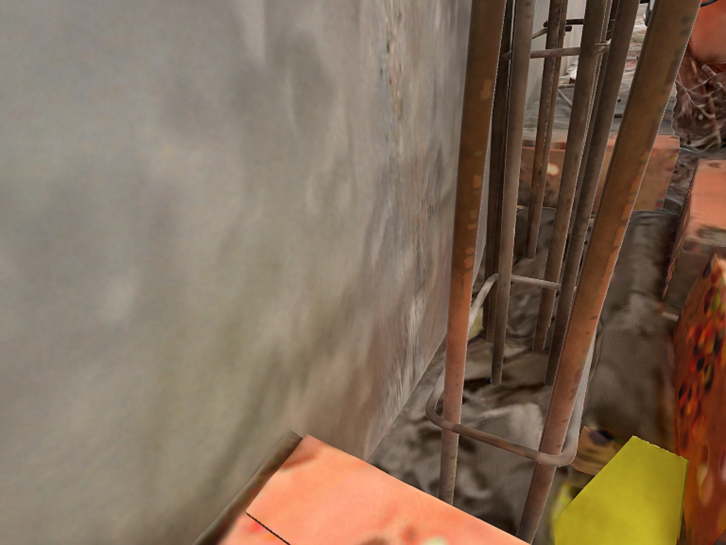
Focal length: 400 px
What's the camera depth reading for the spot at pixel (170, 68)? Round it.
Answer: Somewhere near 0.11 metres.
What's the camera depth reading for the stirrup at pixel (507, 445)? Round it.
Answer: Somewhere near 0.18 metres.
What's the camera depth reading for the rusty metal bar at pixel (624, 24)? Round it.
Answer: Somewhere near 0.19 metres.
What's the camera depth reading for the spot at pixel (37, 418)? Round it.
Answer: Somewhere near 0.10 metres.
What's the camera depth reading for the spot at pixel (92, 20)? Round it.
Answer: Somewhere near 0.09 metres.
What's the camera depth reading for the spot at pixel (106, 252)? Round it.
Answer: Somewhere near 0.11 metres.
